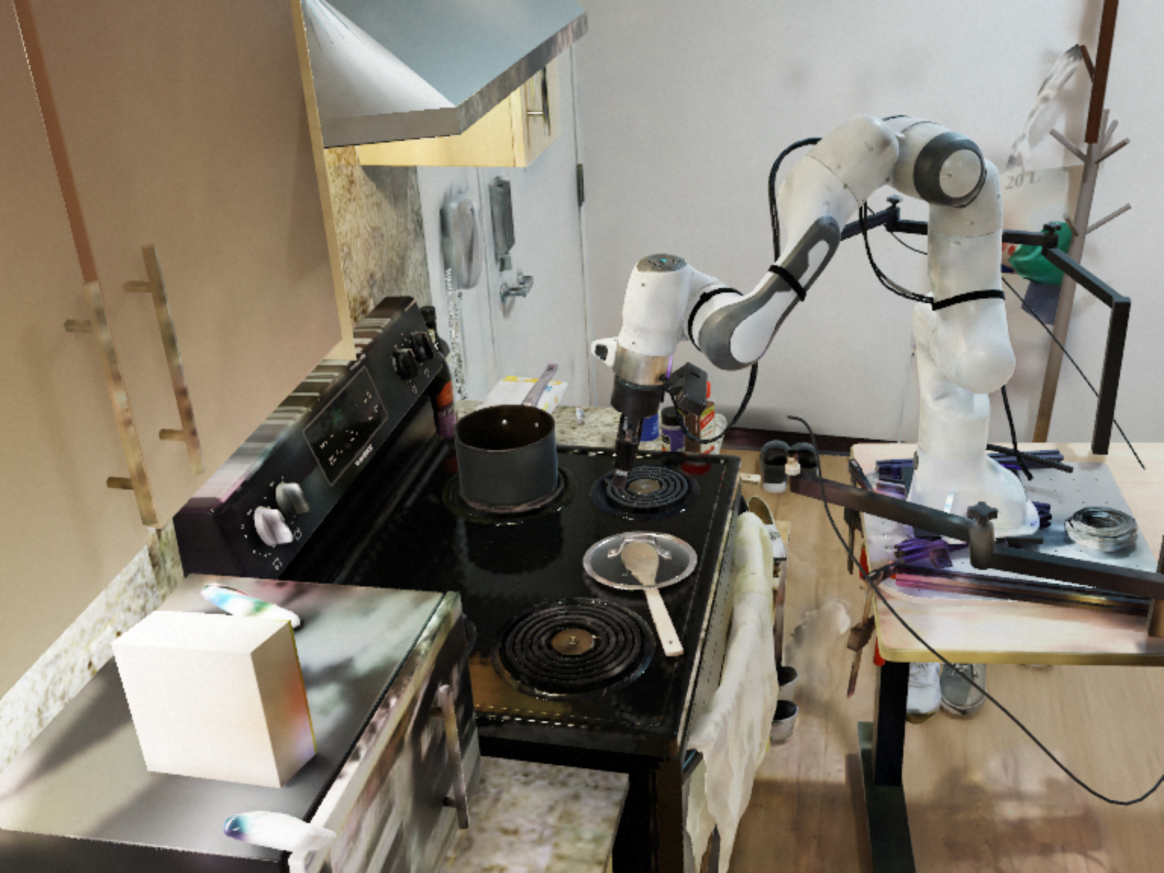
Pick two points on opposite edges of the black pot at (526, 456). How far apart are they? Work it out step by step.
True size ≈ 18.0 cm
Opposite edges: (453, 434), (554, 434)
Size in pixels = 554 - 453 = 101 px
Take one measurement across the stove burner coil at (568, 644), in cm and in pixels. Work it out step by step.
True size ≈ 18.9 cm
Opposite edges: (508, 644), (641, 644)
Size in pixels = 641 - 508 = 133 px
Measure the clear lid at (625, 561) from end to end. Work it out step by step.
True size ≈ 17.6 cm
Opposite edges: (583, 561), (696, 561)
Size in pixels = 696 - 583 = 113 px
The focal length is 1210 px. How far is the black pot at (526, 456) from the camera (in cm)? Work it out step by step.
Distance from the camera = focal length · true size / size in pixels = 1210 · 18.0 / 101 = 215.6 cm
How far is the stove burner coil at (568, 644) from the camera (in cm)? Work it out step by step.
Distance from the camera = focal length · true size / size in pixels = 1210 · 18.9 / 133 = 171.9 cm
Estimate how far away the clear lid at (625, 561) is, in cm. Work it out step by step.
Distance from the camera = focal length · true size / size in pixels = 1210 · 17.6 / 113 = 188.5 cm
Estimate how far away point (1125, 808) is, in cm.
262.5
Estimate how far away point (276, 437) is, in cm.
172.1
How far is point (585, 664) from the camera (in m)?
1.674
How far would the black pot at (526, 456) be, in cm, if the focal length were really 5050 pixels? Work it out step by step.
Distance from the camera = focal length · true size / size in pixels = 5050 · 18.0 / 101 = 900.0 cm
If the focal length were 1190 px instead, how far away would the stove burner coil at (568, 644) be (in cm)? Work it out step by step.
Distance from the camera = focal length · true size / size in pixels = 1190 · 18.9 / 133 = 169.1 cm
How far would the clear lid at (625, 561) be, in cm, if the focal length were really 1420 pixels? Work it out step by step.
Distance from the camera = focal length · true size / size in pixels = 1420 · 17.6 / 113 = 221.2 cm
